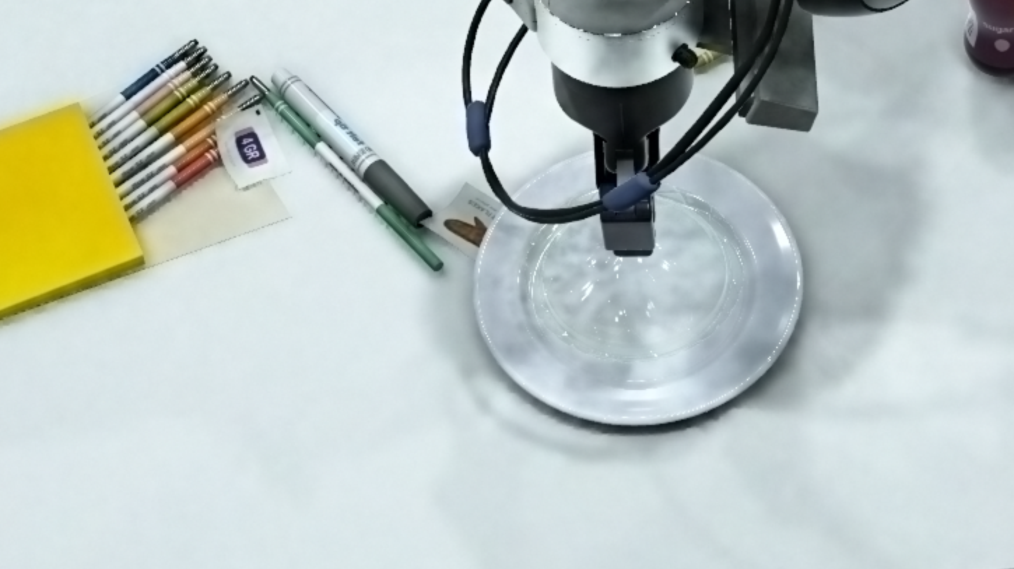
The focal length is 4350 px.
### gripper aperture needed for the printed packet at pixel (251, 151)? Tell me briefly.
Around 0.03 m across.

